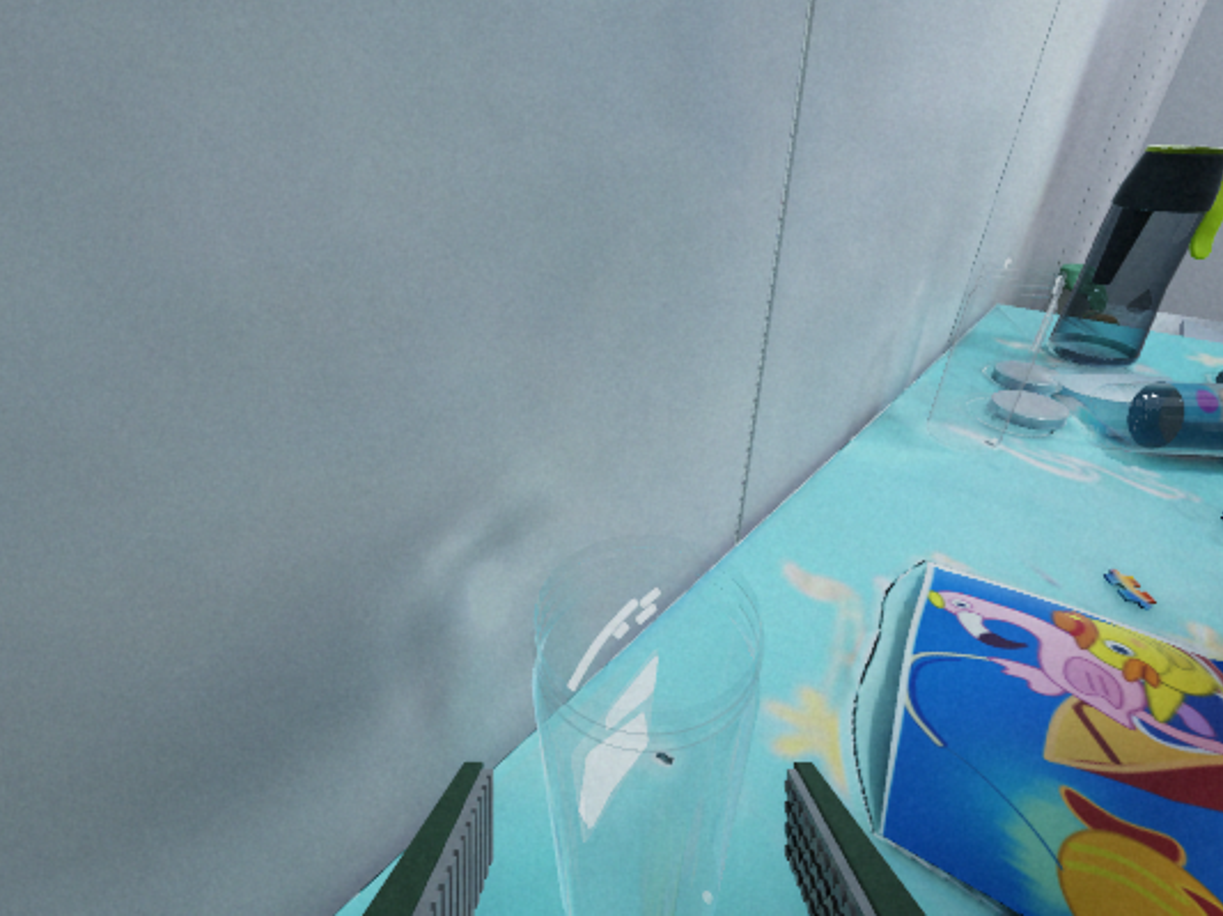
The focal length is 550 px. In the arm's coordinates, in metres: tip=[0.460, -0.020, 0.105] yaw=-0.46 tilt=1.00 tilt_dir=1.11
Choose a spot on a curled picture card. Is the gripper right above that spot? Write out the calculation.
Curled picture card: pixel (1077, 712)
Where the gripper would land: (635, 884)
Offset right in the picture ~ 0.158 m
Offset up in the picture ~ 0.046 m
Picture right, in the arm's axes = (cos(yaw), sin(yaw)) = (cos(-0.46), sin(-0.46)) = (0.896, -0.444)
Picture up, in the arm's axes = (-sin(yaw), cos(yaw)) = (0.444, 0.896)
Move = offset right * picture right + offset up * picture up = 0.158 * (0.896, -0.444) + 0.046 * (0.444, 0.896) = (0.162, -0.029) m
Goal = tip + move = (0.460, -0.020) + (0.162, -0.029) = (0.622, -0.049) m
Distance to move = sqrt(0.162**2 + (-0.029)**2) = 0.165 m
Lined up (within 0.02 m)? 0.165 >= 0.02, so no
